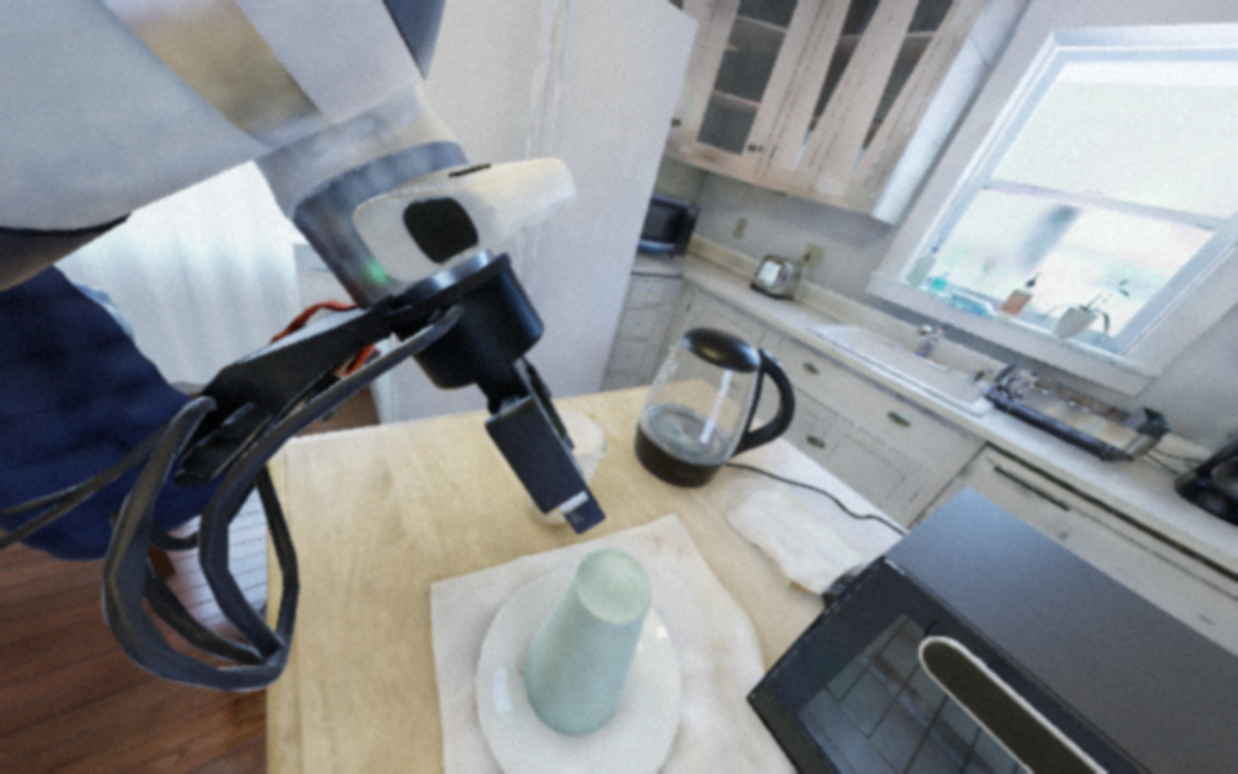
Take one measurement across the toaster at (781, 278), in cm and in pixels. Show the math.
Physical size ~ 25.6 cm
Edges: (756, 268), (800, 286)
Apparent size = sqrt((800 - 756)**2 + (286 - 268)**2) = 48 px
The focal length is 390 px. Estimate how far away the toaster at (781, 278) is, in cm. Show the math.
Distance = focal length * physical size / apparent size = 390 * 25.6 / 48 = 208.0 cm
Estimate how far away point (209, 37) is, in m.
0.081
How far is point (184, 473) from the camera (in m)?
0.124
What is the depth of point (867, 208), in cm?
161.8
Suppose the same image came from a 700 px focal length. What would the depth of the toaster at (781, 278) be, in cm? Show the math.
Distance = focal length * physical size / apparent size = 700 * 25.6 / 48 = 373.3 cm
